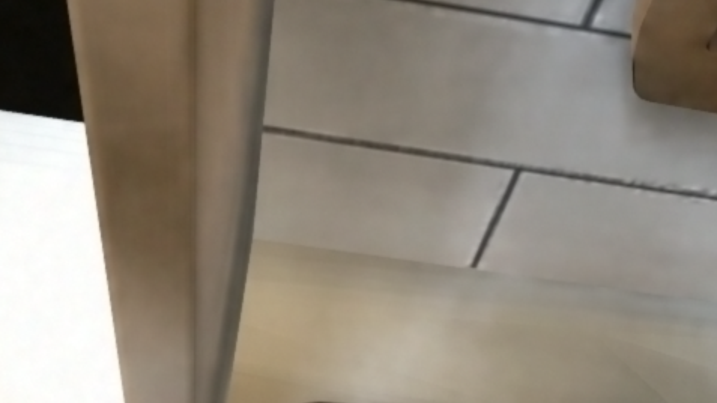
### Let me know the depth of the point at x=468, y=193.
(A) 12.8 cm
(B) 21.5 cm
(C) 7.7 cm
B

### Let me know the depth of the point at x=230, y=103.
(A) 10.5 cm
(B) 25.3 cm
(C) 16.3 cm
A

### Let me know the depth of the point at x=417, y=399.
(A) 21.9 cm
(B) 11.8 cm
A

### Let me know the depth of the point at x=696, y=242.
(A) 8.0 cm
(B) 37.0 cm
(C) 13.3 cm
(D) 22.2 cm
D

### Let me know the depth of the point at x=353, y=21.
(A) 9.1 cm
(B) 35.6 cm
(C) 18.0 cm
C

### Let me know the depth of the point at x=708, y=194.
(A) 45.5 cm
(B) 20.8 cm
B

